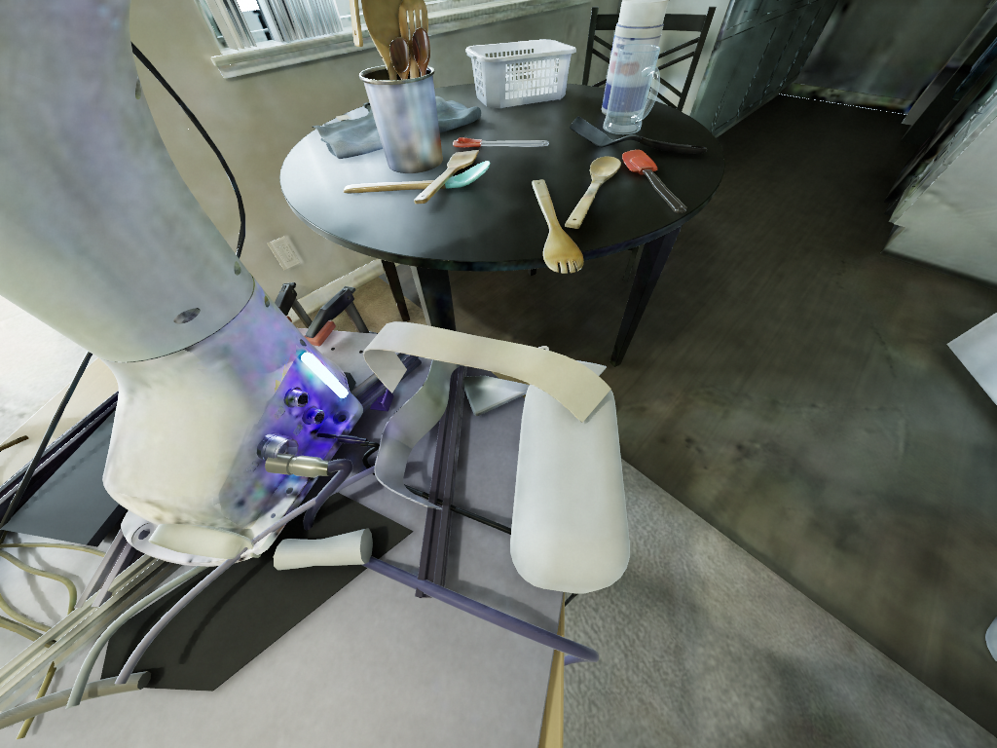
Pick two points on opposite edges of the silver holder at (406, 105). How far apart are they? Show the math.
Real size ≈ 12.8 cm
Opposite edges: (375, 121), (437, 115)
Apparent size = √((437 - 375)² + (121 - 115)²) = 62 px
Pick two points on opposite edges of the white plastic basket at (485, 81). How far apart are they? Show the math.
Real size ≈ 27.7 cm
Opposite edges: (474, 77), (568, 69)
Apparent size = √((568 - 474)² + (77 - 69)²) = 94 px
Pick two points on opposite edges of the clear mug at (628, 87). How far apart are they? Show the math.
Real size ≈ 11.6 cm
Opposite edges: (611, 84), (658, 94)
Apparent size = √((658 - 611)² + (94 - 84)²) = 48 px
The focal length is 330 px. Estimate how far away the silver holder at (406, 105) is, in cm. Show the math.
Depth = focal length × real size / apparent size = 330 × 12.8 / 62 = 68.1 cm
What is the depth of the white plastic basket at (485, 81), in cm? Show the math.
Depth = focal length × real size / apparent size = 330 × 27.7 / 94 = 97.2 cm
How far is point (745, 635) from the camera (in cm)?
82.4
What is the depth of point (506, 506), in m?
0.31
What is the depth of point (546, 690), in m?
0.24
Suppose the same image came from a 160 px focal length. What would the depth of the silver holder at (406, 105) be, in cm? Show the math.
Depth = focal length × real size / apparent size = 160 × 12.8 / 62 = 33.0 cm
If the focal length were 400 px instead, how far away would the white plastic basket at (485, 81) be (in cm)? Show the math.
Depth = focal length × real size / apparent size = 400 × 27.7 / 94 = 117.9 cm
